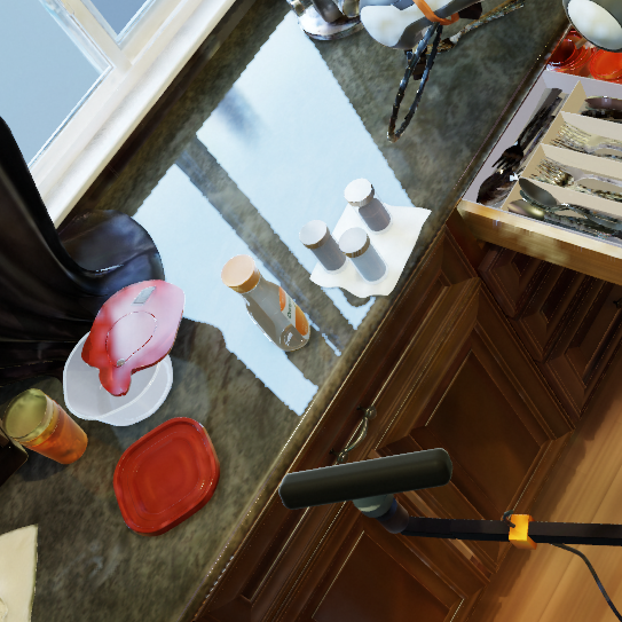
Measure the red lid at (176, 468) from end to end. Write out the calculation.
True size ≈ 15.8 cm
Endpoints: (119, 508), (212, 445)
Size in pixels = √((212 − 119)² + (508 − 445)²) = 112 px
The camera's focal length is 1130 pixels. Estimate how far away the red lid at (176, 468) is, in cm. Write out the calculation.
Depth = focal length × true size ÷ size in pixels = 1130 × 15.8 ÷ 112 = 159.4 cm
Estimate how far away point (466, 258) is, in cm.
180.9
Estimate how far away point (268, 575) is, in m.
1.621
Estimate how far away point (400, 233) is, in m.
1.702
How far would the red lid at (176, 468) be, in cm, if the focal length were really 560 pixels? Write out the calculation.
Depth = focal length × true size ÷ size in pixels = 560 × 15.8 ÷ 112 = 79.0 cm
